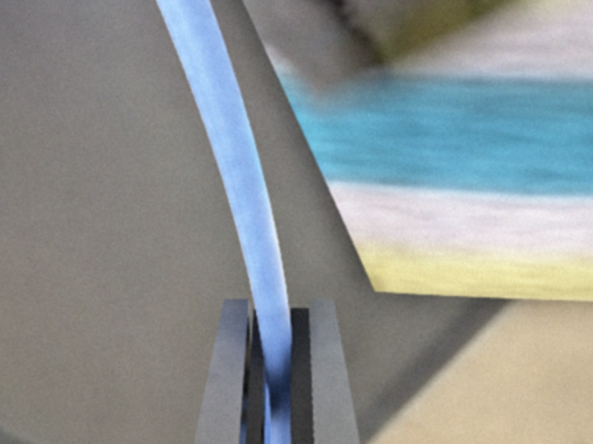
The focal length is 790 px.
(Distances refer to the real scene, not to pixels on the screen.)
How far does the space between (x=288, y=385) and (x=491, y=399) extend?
0.083 meters

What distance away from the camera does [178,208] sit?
0.524ft

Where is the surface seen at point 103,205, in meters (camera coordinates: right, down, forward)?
(-0.039, -0.003, 0.159)

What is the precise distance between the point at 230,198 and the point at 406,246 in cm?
6.5

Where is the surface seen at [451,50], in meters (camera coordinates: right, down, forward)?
(0.026, -0.029, 0.135)

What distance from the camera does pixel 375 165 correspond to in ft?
0.485

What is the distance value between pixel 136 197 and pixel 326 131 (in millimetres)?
42

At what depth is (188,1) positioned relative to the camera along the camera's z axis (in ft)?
0.292

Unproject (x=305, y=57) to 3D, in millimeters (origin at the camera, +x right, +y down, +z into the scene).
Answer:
(2, -29, 138)

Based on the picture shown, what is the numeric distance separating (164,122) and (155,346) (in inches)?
2.19

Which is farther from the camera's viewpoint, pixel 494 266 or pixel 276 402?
pixel 494 266

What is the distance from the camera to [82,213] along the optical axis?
0.526 ft

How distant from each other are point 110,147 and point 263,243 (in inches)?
2.35

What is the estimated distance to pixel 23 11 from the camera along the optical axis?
13.9cm

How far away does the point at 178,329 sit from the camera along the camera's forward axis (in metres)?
0.176

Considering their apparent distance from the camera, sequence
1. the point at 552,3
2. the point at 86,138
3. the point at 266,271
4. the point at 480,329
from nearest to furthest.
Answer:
the point at 266,271 → the point at 552,3 → the point at 86,138 → the point at 480,329

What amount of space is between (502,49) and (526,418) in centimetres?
9.6

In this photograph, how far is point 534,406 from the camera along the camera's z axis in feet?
0.612

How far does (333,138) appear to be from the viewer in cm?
14.6

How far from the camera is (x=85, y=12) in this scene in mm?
139

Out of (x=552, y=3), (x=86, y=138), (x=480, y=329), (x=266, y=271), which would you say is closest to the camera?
(x=266, y=271)

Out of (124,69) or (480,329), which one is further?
(480,329)
